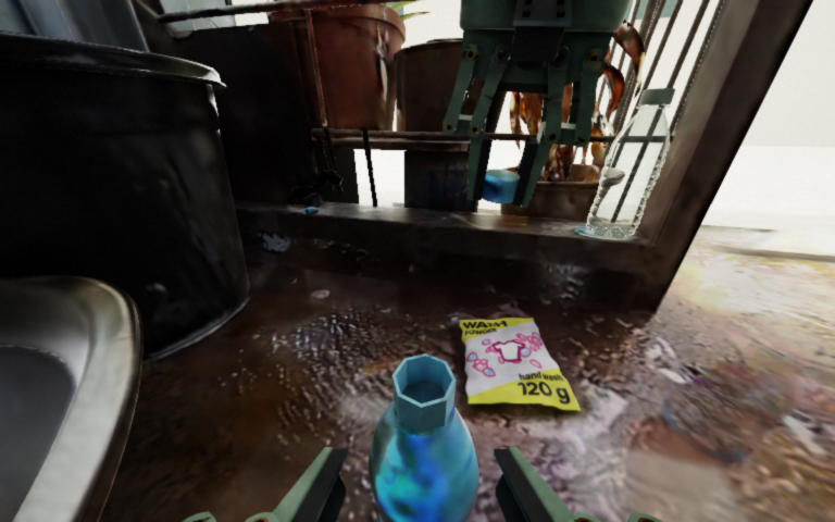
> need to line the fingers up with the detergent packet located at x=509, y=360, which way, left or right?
right
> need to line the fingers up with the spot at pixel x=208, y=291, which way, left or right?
left
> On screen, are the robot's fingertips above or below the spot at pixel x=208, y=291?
below
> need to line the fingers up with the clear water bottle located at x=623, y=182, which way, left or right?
right
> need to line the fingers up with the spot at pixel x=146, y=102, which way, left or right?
left
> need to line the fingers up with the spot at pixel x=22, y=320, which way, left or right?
left
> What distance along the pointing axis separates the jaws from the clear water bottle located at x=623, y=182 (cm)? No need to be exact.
16 cm
